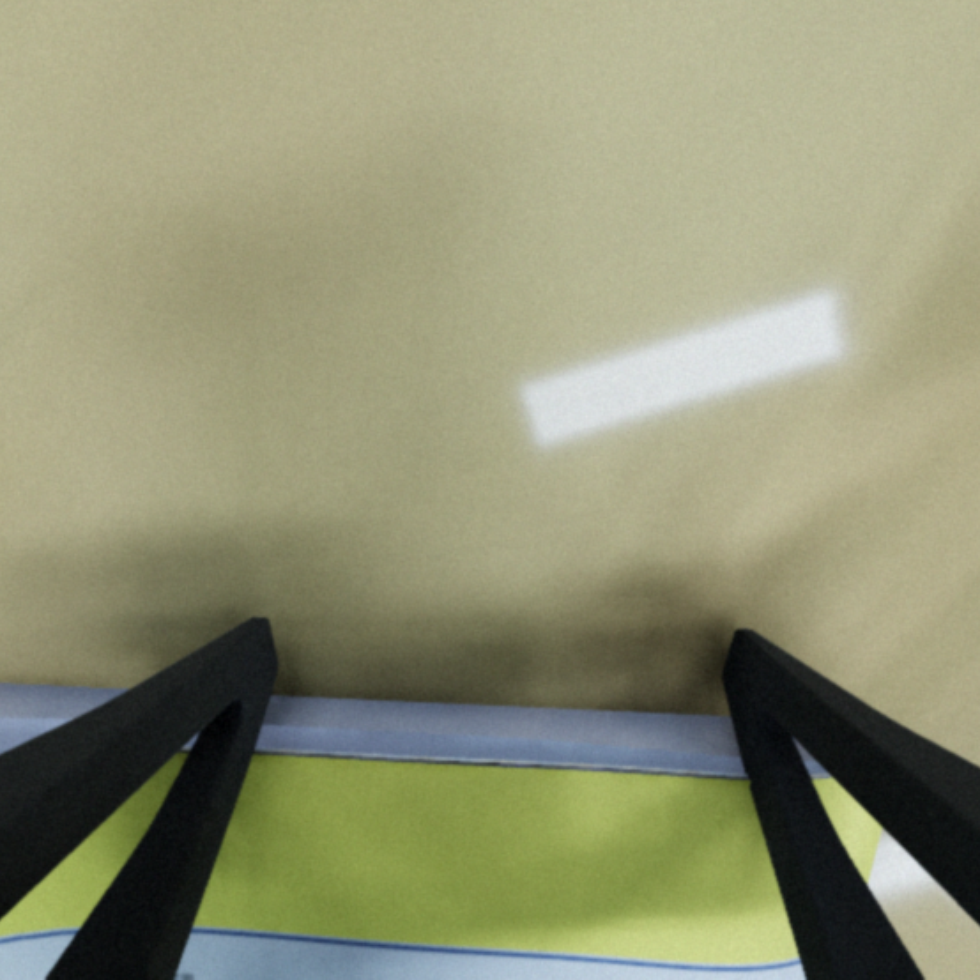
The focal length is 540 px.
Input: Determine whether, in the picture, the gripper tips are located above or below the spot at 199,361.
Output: below
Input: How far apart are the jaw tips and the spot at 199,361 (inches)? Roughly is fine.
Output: 3 in
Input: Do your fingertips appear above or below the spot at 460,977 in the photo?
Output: above
